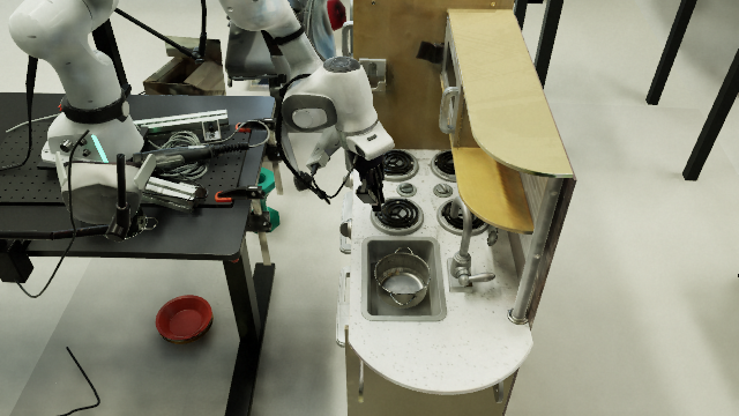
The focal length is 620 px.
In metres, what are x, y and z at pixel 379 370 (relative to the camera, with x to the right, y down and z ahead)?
(0.020, 0.323, 1.243)

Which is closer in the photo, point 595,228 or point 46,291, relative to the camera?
point 46,291

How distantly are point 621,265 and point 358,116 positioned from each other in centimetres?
142.6

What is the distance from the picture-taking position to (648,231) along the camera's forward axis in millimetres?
2351

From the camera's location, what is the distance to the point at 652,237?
2.329 m

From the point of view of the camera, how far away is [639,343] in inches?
77.85

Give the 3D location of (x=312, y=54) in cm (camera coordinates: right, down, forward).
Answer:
(-11.5, -30.9, 125.9)

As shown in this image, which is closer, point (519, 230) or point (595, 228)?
point (519, 230)

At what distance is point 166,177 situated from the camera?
1441mm

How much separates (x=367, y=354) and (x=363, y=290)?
16.5 cm

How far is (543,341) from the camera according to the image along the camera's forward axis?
198.0 cm

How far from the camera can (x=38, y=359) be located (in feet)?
6.274

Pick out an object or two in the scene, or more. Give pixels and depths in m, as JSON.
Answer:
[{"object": "tap lever", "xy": [467, 280], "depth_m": 1.353}, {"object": "faucet", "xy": [469, 222], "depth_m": 1.309}, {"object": "silver pot", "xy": [396, 289], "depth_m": 1.482}, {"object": "grey cable", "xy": [178, 138], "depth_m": 1.503}, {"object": "red dish", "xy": [184, 314], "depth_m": 2.024}]

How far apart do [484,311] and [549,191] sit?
37.0 cm

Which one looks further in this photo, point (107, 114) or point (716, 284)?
point (716, 284)

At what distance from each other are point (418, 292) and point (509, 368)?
0.266 m

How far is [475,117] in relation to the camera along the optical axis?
115.8cm

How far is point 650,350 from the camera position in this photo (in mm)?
1959
